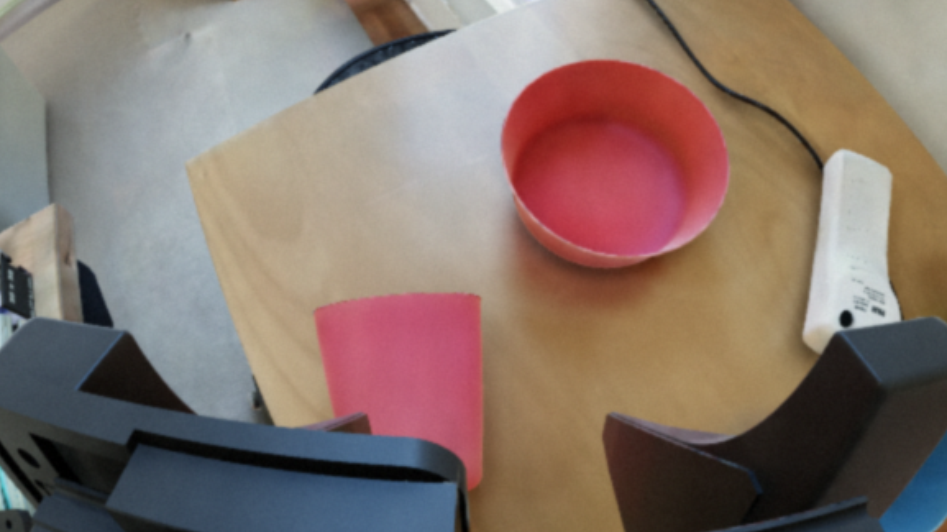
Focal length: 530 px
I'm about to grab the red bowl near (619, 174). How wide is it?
12.1 cm.
